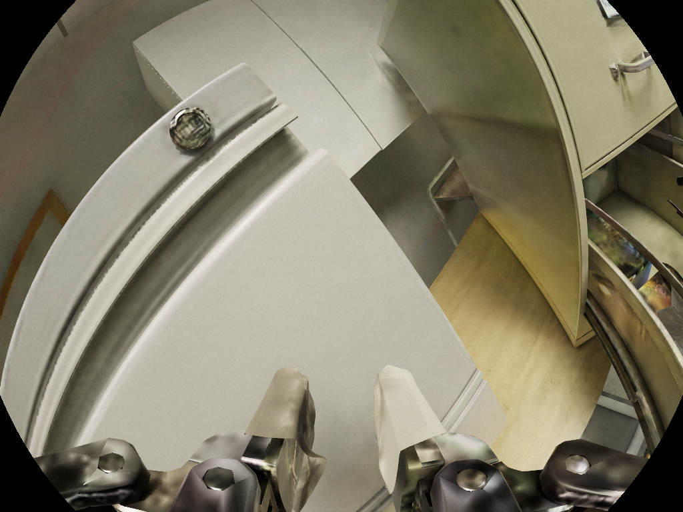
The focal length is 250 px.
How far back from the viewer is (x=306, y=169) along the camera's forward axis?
0.123 m

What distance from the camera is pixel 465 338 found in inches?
24.65

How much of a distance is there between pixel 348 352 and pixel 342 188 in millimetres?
95

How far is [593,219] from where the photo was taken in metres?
0.304

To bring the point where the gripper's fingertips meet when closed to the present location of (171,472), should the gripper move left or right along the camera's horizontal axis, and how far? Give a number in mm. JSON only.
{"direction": "left", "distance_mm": 32}

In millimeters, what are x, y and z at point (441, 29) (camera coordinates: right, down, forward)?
(146, -330, 244)

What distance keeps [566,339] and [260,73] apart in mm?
1030

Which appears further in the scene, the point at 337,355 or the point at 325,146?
the point at 325,146

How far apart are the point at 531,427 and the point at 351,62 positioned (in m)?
1.111

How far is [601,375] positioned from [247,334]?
657 mm

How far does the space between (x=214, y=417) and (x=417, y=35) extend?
1.939ft

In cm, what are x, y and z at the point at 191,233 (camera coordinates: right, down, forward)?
(-7.6, -1.2, 11.2)

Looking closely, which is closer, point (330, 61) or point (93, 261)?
point (93, 261)

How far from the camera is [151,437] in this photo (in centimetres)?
8.7

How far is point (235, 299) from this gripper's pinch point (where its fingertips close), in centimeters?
6.9

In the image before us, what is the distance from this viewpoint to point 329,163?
0.128 metres

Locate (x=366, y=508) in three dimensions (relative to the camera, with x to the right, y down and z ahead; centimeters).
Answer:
(2.7, 27.7, 17.9)

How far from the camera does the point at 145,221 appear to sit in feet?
0.294

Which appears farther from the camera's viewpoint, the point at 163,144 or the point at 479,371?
the point at 479,371

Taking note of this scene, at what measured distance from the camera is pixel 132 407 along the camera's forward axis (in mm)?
83

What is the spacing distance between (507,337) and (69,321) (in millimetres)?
750

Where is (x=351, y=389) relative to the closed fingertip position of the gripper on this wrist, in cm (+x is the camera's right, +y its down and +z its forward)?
(0.5, 3.9, 7.7)

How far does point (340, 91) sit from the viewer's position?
26.12 inches

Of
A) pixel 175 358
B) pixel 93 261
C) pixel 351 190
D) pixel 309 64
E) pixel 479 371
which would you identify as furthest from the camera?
pixel 309 64

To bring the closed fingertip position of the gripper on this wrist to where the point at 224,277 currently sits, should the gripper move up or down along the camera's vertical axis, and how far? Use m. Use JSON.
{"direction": "up", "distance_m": 0.039}

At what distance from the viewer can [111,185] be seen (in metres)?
0.076

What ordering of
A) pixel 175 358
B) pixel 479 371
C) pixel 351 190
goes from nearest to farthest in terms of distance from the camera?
pixel 175 358, pixel 351 190, pixel 479 371
